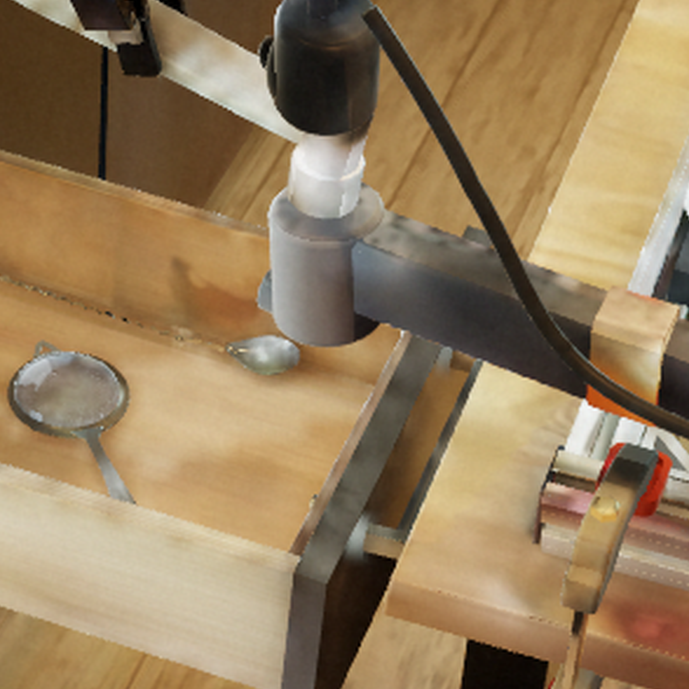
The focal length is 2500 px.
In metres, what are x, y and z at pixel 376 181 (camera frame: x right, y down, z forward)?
(0.034, -0.176, 2.717)

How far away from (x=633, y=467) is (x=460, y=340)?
0.56 meters

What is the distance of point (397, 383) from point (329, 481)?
72mm

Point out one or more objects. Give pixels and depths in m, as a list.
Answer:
- metal strainer (50,397): 1.522 m

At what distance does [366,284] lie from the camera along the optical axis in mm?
678

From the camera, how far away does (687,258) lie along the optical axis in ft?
4.50

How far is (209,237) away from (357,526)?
284mm

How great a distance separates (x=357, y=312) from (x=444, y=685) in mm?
1538

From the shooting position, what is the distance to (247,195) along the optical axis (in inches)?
105.51

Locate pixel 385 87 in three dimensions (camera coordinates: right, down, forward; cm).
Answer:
(4.6, -29.0, 284.7)

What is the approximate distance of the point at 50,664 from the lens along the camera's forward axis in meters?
2.17

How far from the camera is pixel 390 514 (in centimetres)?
143.0

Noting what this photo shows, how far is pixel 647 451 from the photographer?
4.104 feet

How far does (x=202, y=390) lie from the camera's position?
156.1 cm

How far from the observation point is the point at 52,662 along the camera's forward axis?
2172mm
